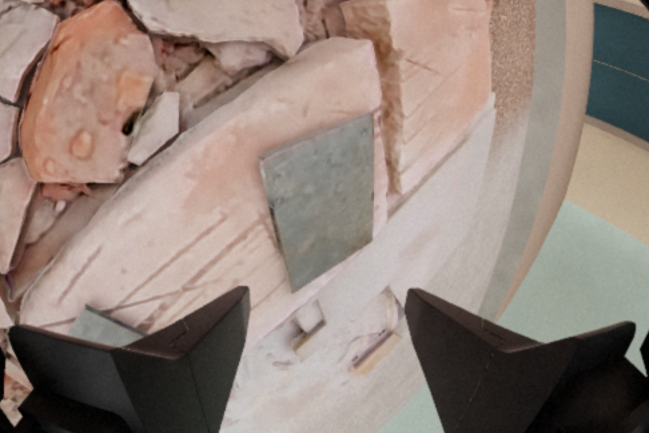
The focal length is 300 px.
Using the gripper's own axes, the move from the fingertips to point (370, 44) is 1.7 inches to the right, 5.4 inches up and 5.6 inches forward.
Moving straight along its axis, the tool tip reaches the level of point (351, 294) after 10.7 inches.
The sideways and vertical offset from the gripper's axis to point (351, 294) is 2.3 inches to the right and 6.0 inches down.
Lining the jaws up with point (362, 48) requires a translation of 1.4 inches to the right and 5.2 inches up.
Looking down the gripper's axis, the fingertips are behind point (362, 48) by 5.4 inches.
